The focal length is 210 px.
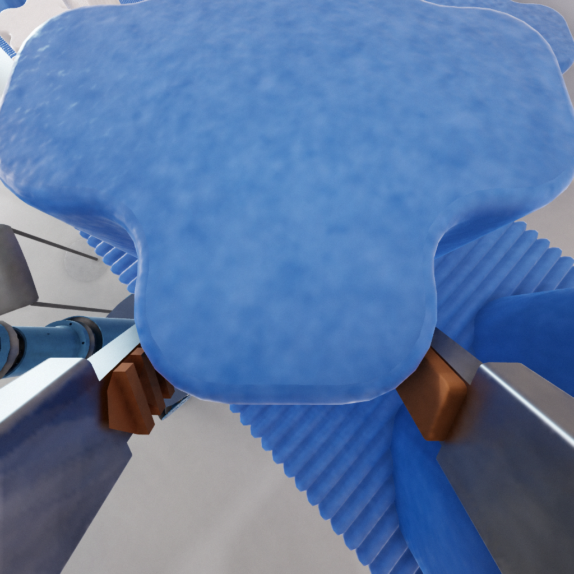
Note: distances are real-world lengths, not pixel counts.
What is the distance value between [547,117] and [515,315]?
5.9 cm

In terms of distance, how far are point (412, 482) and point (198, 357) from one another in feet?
0.258

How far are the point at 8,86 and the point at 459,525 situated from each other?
0.144 m

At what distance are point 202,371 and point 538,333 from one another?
0.316ft

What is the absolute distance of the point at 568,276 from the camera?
3.62 inches

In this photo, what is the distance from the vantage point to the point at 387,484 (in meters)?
0.076

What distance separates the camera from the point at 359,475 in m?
0.075

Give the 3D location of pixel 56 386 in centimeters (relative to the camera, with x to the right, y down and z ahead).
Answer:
(-3.0, 1.3, 2.7)

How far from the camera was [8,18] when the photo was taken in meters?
0.347

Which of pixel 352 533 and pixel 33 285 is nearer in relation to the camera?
pixel 352 533

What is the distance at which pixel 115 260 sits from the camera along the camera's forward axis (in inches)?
3.66

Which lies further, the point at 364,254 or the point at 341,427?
the point at 341,427

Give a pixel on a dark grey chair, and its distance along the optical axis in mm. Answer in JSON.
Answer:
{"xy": [18, 273], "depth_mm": 809}

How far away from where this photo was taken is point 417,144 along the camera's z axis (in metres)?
0.044

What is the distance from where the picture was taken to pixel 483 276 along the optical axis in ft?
0.297

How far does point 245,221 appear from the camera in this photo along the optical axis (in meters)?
0.041

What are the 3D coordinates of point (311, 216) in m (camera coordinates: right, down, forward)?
(0.005, -0.014, 0.041)
